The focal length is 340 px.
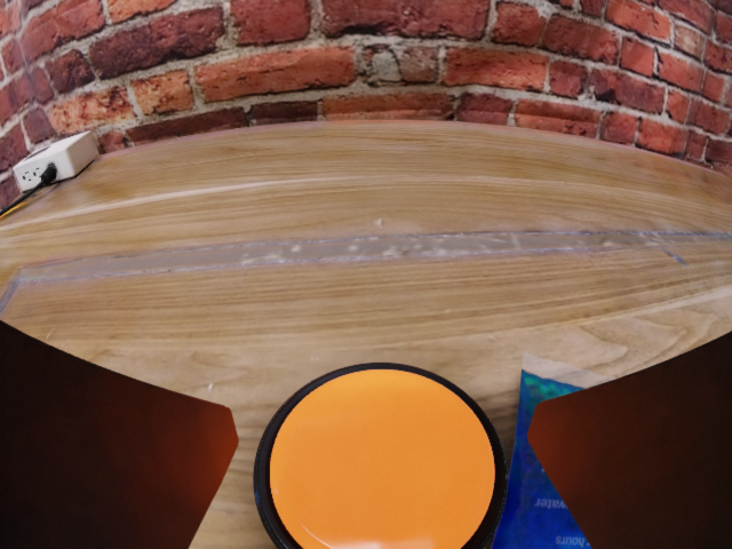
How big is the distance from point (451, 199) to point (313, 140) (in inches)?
7.12

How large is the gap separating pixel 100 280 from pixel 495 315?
0.883 ft

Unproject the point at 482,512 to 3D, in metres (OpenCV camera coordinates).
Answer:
(0.035, 0.071, 0.080)

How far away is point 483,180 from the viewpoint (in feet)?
0.97

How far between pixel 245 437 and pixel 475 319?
13.1 centimetres

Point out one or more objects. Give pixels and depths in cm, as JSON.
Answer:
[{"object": "white power outlet box", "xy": [64, 159], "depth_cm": 31.0}]

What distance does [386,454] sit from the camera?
93 mm

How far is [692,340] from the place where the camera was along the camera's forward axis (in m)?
0.16

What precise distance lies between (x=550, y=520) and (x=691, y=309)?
0.22 meters

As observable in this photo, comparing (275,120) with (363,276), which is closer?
(363,276)

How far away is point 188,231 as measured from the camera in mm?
236

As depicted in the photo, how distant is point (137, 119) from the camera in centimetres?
35.5

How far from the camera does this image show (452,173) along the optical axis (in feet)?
0.99

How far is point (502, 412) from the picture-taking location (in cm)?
13.9

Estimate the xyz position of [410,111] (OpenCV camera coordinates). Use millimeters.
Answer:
(60, -222, 425)

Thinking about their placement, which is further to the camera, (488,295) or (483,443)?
(488,295)

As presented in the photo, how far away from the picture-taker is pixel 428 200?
0.27m

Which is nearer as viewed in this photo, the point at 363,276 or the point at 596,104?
the point at 363,276
